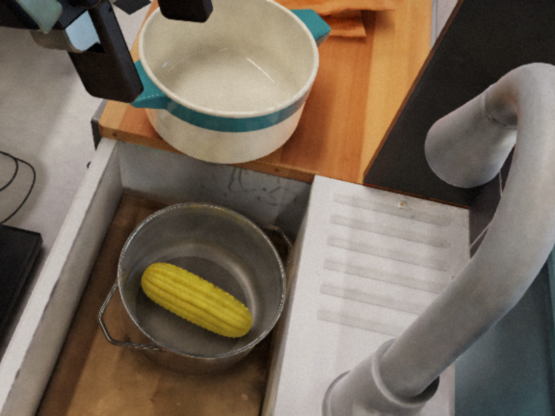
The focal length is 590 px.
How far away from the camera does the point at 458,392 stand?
30.3 centimetres

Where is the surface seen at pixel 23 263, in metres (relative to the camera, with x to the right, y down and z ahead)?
(-0.403, 0.088, 0.932)

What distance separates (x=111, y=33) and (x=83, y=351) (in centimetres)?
29.8

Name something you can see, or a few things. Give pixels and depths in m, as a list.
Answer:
- yellow corn [194, 296]: 0.439 m
- gray faucet spout [455, 145]: 0.268 m

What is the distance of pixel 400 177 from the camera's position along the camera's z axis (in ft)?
1.40

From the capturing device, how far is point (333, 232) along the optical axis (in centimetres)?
41.1

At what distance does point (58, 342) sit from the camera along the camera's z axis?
0.41 meters

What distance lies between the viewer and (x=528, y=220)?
0.18m

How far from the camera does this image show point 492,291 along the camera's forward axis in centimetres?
19.4

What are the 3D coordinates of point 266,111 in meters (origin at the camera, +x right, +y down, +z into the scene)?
(-0.007, -0.062, 0.379)

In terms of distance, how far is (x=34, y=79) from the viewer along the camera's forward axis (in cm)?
119.4

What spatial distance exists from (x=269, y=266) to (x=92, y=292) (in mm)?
136

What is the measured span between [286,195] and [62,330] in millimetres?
192

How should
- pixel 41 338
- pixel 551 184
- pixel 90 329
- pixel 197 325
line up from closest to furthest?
1. pixel 551 184
2. pixel 41 338
3. pixel 90 329
4. pixel 197 325

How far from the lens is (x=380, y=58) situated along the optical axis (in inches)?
20.37

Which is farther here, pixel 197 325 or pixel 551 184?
pixel 197 325

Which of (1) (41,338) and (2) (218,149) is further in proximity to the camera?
(2) (218,149)

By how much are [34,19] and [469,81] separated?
0.855 feet
